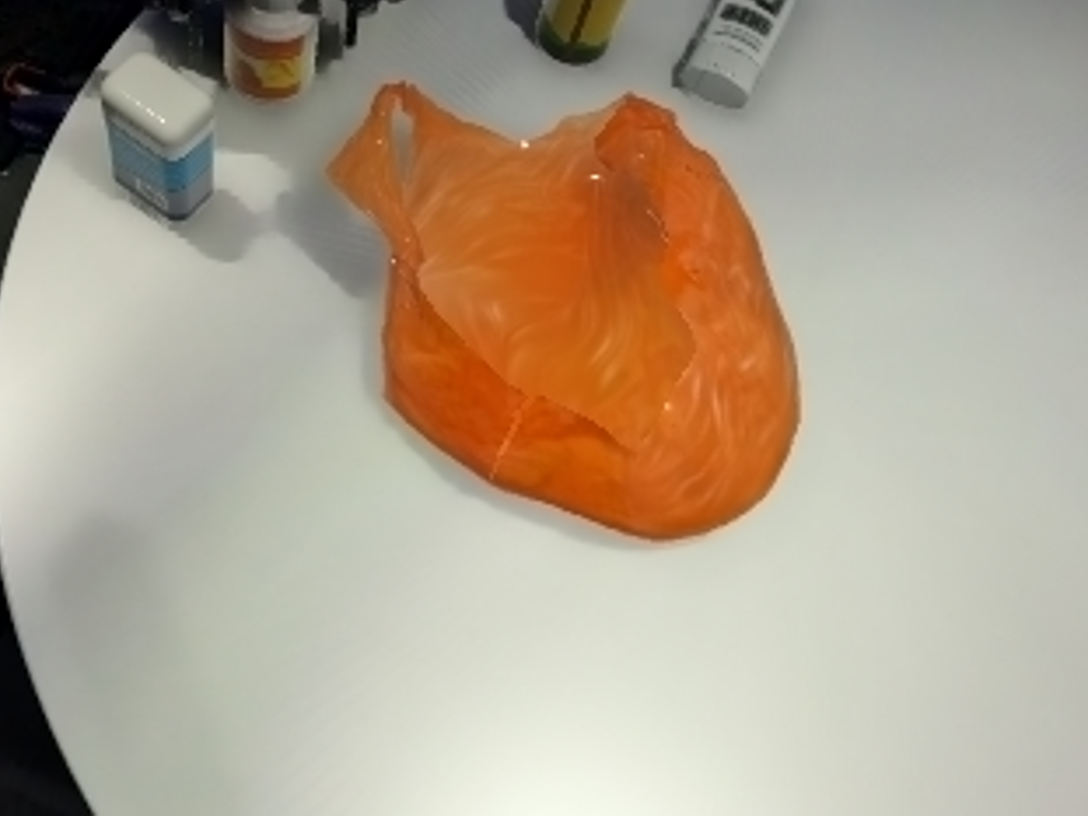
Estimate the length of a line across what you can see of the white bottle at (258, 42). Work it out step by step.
Physical size ≈ 5.7 cm
Endpoints: (223, 42), (318, 42)
Size in pixels = 318 - 223 = 95 px
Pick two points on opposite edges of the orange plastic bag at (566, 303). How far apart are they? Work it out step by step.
Physical size ≈ 21.2 cm
Endpoints: (382, 350), (762, 255)
Size in pixels = sqrt((762 - 382)^2 + (350 - 255)^2) = 392 px
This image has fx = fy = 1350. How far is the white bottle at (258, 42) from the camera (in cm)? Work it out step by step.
Distance from the camera = focal length * physical size / size in pixels = 1350 * 5.7 / 95 = 81.0 cm
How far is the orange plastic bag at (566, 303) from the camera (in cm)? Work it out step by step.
Distance from the camera = focal length * physical size / size in pixels = 1350 * 21.2 / 392 = 73.0 cm
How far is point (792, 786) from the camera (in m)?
0.681
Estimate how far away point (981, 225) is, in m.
0.854
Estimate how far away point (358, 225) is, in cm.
81.3
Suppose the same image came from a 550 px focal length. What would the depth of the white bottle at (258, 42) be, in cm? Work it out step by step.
Distance from the camera = focal length * physical size / size in pixels = 550 * 5.7 / 95 = 33.0 cm
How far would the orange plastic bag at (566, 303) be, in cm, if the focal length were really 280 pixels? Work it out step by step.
Distance from the camera = focal length * physical size / size in pixels = 280 * 21.2 / 392 = 15.1 cm
